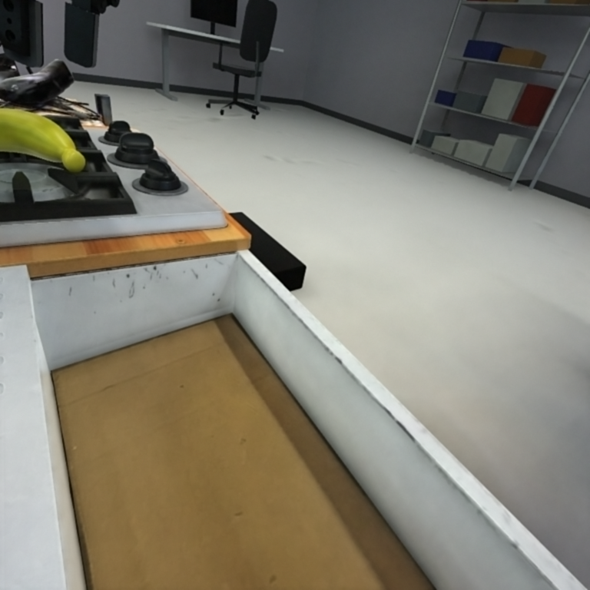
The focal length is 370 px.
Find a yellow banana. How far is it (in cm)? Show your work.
Location: (40, 132)
Edge pixels: (36, 156), (47, 119)
Size in the image = √((47 − 36)² + (156 − 119)²) = 39 px
Real size ≈ 3.0 cm
Depth = focal length × real size ÷ size in the image = 370 × 3.0 ÷ 39 = 28.5 cm
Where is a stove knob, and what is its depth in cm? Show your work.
Location: (151, 177)
Edge pixels: (156, 190), (169, 165)
Size in the image = √((169 − 156)² + (190 − 165)²) = 28 px
Real size ≈ 2.5 cm
Depth = focal length × real size ÷ size in the image = 370 × 2.5 ÷ 28 = 33.0 cm
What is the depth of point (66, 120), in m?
0.42
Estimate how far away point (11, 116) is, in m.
0.28
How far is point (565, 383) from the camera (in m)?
1.15
